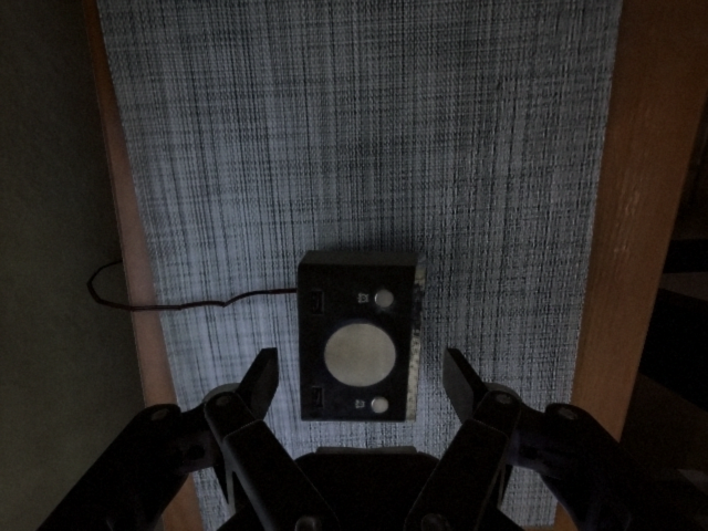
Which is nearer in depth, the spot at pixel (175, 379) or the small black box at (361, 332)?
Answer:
small black box at (361, 332)
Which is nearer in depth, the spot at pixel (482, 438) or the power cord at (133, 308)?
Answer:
spot at pixel (482, 438)
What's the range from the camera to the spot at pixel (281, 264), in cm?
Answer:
21.6
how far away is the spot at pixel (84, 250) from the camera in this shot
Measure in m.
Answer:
0.270
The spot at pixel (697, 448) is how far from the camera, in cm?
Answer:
100.8
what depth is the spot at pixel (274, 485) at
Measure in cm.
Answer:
6.5
